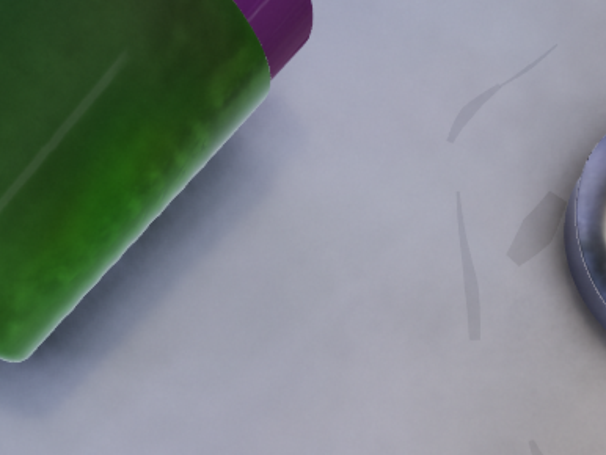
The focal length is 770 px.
[request] How much distance separates the camera from the point at (x=474, y=214)? Give it in inches. A rough figure will do.
[reply] 9 in.
[request] Looking at this photo, what's the depth of the point at (x=277, y=203)? Give it in inches. A rough figure will do.
[reply] 8 in.
[request] is the point at (x=294, y=253) nearer to camera compared to the point at (x=602, y=11)
[reply] Yes.
[request] What's the z-distance of the point at (x=143, y=203) from the camera? Give it in inches. A rough figure will do.
[reply] 6 in.
[request] depth from camera for the point at (x=63, y=418)
Give it in inches. A rough figure will do.
[reply] 7 in.
[request] From the camera, how far is the point at (x=82, y=167)? Give it in inches. A rough figure will do.
[reply] 6 in.
